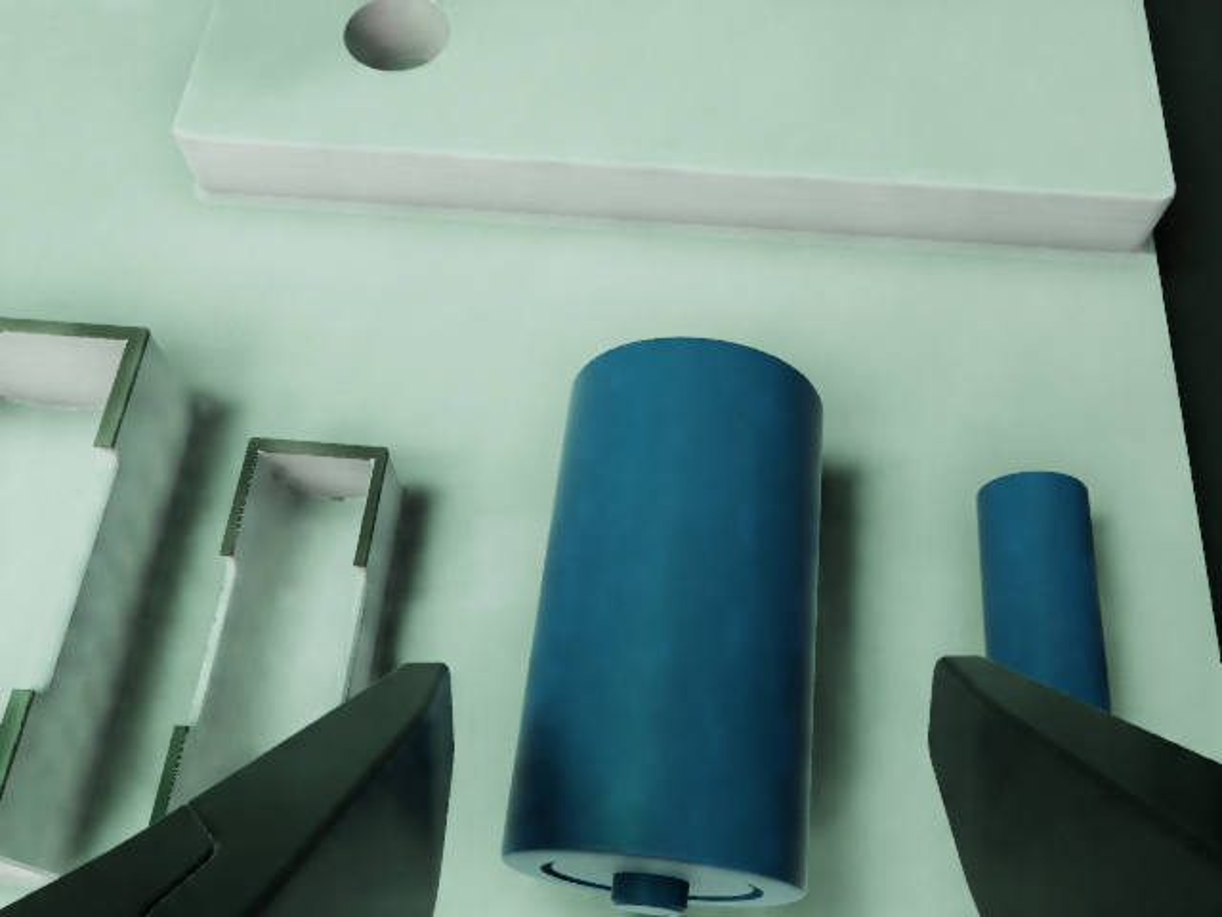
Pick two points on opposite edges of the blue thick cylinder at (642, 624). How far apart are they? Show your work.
True size ≈ 3.1 cm
Endpoints: (534, 621), (814, 631)
Apparent size = √((814 - 534)² + (631 - 621)²) = 280 px
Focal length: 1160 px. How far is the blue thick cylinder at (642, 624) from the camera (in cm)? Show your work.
Distance = focal length × true size / apparent size = 1160 × 3.1 / 280 = 12.8 cm
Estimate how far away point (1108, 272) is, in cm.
17.9
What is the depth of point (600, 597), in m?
0.122
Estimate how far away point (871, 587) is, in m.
0.155
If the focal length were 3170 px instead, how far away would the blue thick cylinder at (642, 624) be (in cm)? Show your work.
Distance = focal length × true size / apparent size = 3170 × 3.1 / 280 = 35.1 cm
